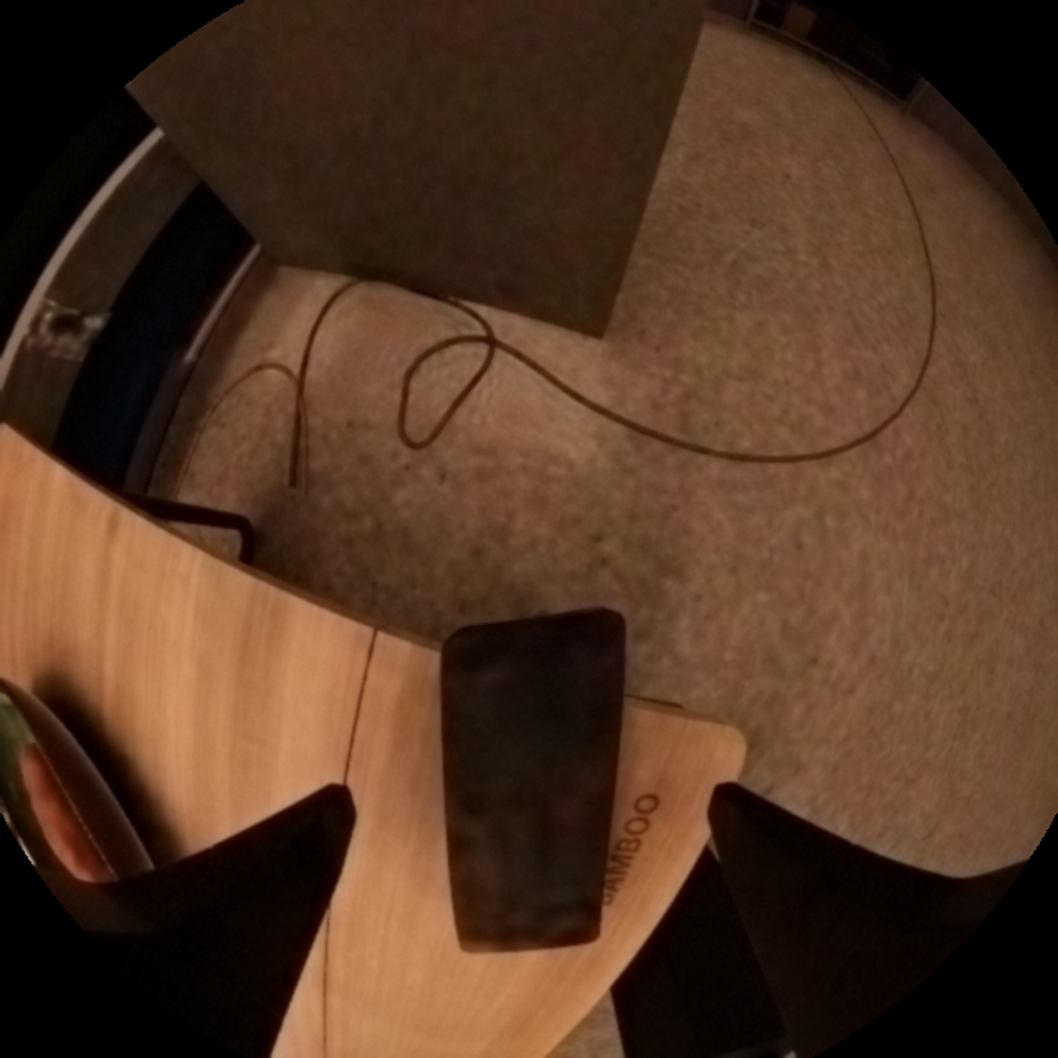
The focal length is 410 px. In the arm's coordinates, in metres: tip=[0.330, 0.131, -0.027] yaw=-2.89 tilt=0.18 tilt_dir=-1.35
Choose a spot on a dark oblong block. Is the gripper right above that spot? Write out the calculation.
Dark oblong block: at (549, 762)
Spot straight below the gripper: (531, 763)
Error right in the image ~ 0.005 m
Error up in the image ~ 0.000 m
Image right, in the arm's axes = (cos(yaw), sin(yaw)) = (cos(-2.89), sin(-2.89)) = (-0.969, -0.249)
Image up, in the arm's axes = (-sin(yaw), cos(yaw)) = (0.249, -0.969)
Move = error right * image right + error up * image up = 0.005 * (-0.969, -0.249) + 0.000 * (0.249, -0.969) = (-0.005, -0.001) m
New position = tip + move = (0.330, 0.131) + (-0.005, -0.001) = (0.325, 0.130) m
Length of the move = sqrt((-0.005)**2 + (-0.001)**2) = 0.005 m
Lined up (within 0.02 m)? 0.005 < 0.02, so yes
